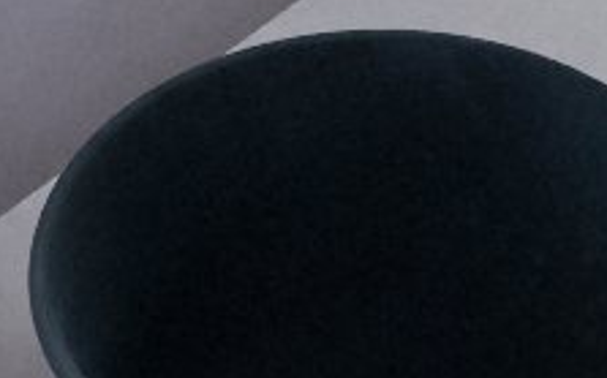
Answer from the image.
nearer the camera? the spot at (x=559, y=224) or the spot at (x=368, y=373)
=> the spot at (x=559, y=224)
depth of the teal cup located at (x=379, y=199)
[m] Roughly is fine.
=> 0.14 meters
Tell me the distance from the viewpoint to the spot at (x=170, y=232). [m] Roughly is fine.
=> 0.12 meters
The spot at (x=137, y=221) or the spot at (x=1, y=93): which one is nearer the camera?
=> the spot at (x=137, y=221)
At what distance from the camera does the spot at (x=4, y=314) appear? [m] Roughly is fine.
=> 0.25 meters
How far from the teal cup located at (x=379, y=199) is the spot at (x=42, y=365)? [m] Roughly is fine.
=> 0.13 meters
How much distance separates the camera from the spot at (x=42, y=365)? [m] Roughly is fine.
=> 0.24 meters
